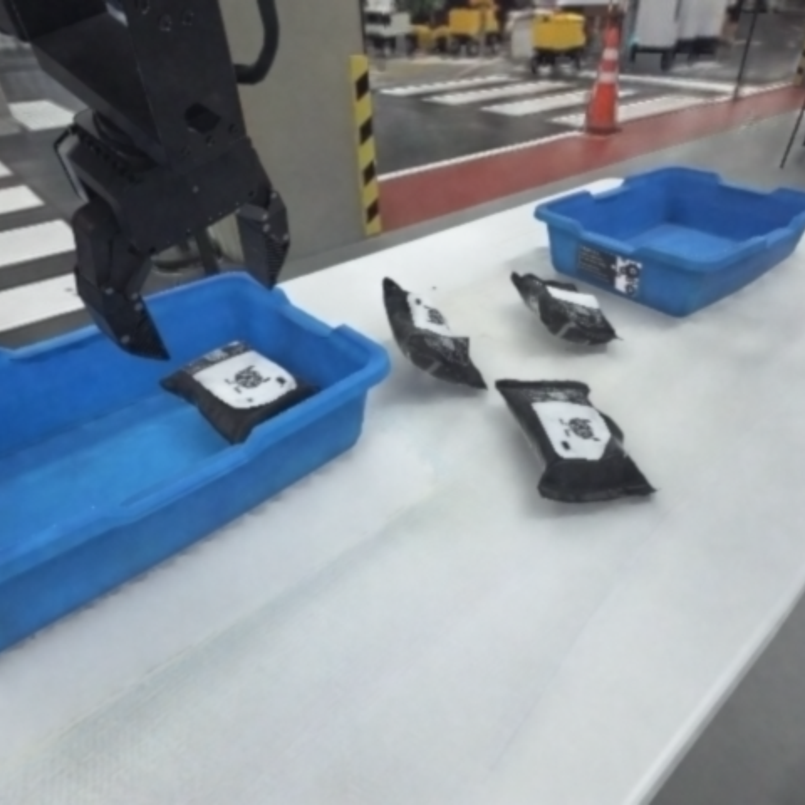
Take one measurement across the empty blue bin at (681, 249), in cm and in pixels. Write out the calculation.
Actual span ≈ 30.9 cm
Edges: (533, 211), (781, 262)
Span in pixels = √((781 - 533)² + (262 - 211)²) = 253 px
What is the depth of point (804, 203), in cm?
71.1
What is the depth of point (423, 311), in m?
0.516
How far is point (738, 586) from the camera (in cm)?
33.6
